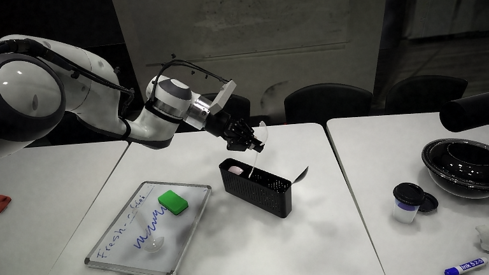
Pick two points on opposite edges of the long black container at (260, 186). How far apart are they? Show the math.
Actual size ~ 26.3 cm
Edge pixels: (219, 168), (291, 202)
Apparent size = sqrt((291 - 219)**2 + (202 - 168)**2) = 80 px
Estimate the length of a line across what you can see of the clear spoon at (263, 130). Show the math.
Actual size ~ 6.3 cm
Edge pixels: (263, 121), (264, 144)
Apparent size = sqrt((264 - 263)**2 + (144 - 121)**2) = 23 px
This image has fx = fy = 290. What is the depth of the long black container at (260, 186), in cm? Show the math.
Depth = focal length * actual size / apparent size = 290 * 26.3 / 80 = 95.3 cm
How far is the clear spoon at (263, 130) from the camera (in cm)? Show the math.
Depth = focal length * actual size / apparent size = 290 * 6.3 / 23 = 79.4 cm
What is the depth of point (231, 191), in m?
1.02
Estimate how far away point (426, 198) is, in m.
0.92
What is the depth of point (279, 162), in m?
1.16
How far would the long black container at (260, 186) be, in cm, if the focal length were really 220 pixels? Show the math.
Depth = focal length * actual size / apparent size = 220 * 26.3 / 80 = 72.3 cm
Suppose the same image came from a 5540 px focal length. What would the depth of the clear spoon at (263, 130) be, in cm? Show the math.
Depth = focal length * actual size / apparent size = 5540 * 6.3 / 23 = 1517.5 cm
